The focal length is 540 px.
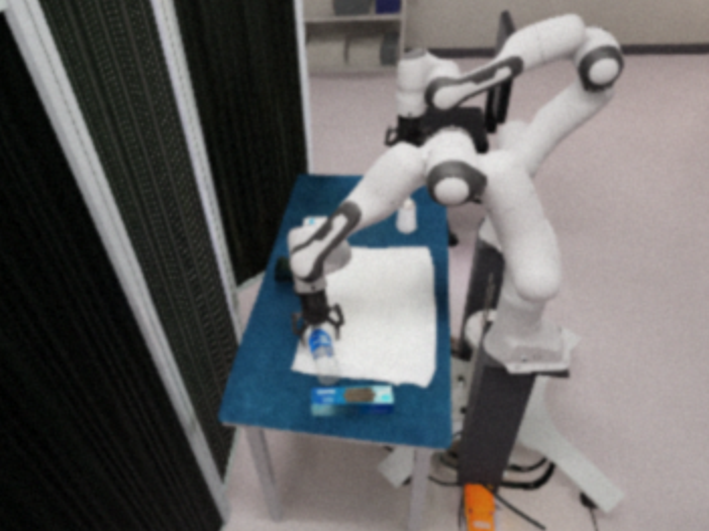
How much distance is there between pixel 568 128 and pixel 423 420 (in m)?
0.913

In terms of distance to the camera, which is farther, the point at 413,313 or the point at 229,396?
the point at 413,313

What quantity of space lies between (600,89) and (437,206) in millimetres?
705

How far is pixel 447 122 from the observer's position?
115.22 inches

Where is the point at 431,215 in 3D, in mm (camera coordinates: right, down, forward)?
(283, -188, 2028)

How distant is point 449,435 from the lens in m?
1.360

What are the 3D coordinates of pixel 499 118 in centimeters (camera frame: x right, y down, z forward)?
(69.9, -71.2, 266.4)

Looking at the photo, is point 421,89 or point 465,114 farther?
point 465,114

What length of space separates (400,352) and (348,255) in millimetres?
345

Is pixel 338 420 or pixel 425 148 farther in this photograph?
pixel 338 420

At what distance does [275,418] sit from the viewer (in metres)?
1.393

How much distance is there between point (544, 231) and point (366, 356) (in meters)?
0.591

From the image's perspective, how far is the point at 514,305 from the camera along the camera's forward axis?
4.555ft

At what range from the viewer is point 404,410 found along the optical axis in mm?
1411

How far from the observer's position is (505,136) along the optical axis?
66.64 inches

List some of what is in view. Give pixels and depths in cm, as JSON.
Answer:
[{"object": "blue wafer box", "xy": [338, 400], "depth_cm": 137.5}]

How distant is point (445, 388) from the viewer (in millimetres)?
1461

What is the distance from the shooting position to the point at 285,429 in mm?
1371
